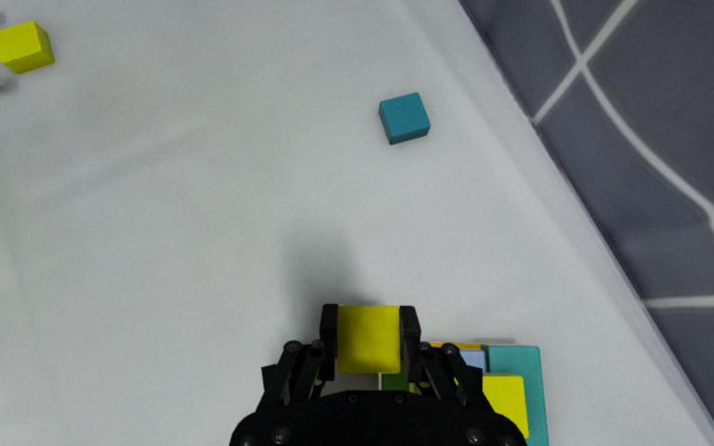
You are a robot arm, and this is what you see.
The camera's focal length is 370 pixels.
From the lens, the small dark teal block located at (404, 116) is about 27.1 cm away.
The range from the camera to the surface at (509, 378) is 20.1 cm.
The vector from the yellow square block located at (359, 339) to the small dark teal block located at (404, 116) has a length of 16.7 cm.
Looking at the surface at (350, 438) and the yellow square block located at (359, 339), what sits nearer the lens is the surface at (350, 438).
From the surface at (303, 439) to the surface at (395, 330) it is 7.4 cm.
